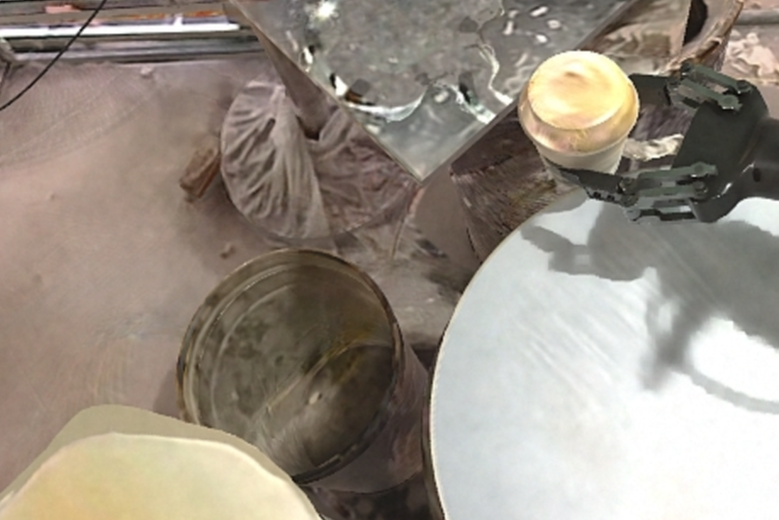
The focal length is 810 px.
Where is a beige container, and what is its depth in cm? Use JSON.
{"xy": [579, 124], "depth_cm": 52.1}
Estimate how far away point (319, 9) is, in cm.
79.1
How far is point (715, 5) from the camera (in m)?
0.831
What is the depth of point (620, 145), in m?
0.550
